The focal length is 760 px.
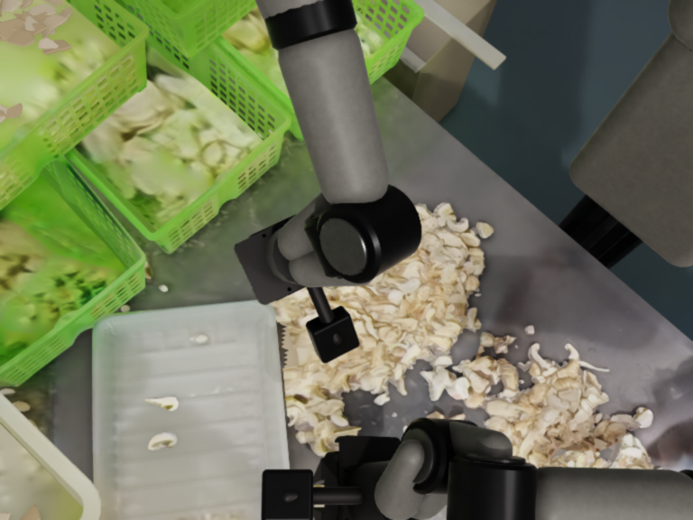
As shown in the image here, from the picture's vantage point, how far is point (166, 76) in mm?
959

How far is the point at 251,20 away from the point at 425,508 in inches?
25.70

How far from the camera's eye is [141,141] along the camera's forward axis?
91.8cm

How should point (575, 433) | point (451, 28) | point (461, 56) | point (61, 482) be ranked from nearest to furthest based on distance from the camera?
point (61, 482) → point (575, 433) → point (451, 28) → point (461, 56)

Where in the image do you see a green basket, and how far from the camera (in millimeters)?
[227, 181], 832 millimeters

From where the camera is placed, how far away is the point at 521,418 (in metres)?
0.86

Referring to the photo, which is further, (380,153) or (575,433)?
(575,433)

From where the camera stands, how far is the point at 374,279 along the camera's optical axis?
0.89 meters

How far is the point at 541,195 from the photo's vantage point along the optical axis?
1772mm

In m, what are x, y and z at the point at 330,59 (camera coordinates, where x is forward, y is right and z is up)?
(0.521, -0.011, 0.138)

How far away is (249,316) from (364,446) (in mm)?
258

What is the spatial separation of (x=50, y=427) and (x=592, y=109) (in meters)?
1.49

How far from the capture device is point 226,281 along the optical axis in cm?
90.1

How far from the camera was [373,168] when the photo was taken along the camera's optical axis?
55.0 cm

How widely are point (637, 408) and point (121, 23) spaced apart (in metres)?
0.72

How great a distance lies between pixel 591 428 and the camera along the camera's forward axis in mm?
864

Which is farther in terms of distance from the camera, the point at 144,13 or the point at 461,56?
the point at 461,56

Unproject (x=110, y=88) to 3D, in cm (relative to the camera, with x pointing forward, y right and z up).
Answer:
(79.9, -24.9, 18.2)
